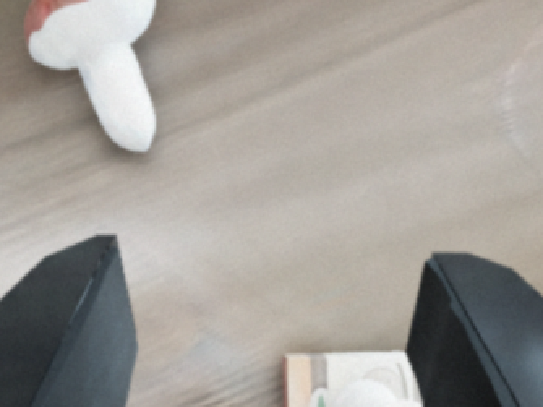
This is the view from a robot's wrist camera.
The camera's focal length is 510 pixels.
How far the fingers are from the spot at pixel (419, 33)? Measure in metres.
0.219 m

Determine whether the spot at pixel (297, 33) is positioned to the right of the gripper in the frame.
yes

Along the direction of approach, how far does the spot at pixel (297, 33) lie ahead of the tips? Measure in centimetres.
19.8 cm

